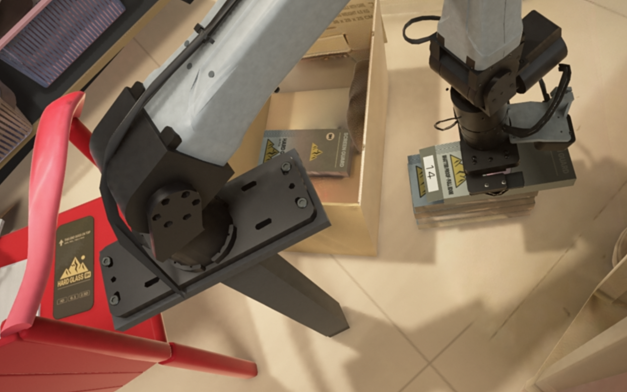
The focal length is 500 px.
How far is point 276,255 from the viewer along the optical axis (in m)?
0.572

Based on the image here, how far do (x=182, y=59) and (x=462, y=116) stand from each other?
1.174 feet

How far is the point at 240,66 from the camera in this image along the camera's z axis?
29.6 centimetres

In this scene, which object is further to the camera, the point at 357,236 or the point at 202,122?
the point at 357,236

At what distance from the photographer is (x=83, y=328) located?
0.470m

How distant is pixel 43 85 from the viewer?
1070 mm

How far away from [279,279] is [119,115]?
0.270m

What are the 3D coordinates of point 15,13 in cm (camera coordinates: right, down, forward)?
(-59.7, -36.5, 100.0)

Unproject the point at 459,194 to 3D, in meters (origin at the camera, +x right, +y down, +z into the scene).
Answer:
(0.217, -0.002, 0.746)

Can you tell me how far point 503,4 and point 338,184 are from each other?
572mm

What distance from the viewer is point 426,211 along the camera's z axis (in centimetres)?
80.3

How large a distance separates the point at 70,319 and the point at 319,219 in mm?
467

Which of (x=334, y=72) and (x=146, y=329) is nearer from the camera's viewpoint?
(x=146, y=329)

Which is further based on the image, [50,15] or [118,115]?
[50,15]

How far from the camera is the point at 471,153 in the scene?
0.632 metres

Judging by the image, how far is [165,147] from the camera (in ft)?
0.975

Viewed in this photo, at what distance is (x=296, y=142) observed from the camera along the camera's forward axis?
3.229 feet
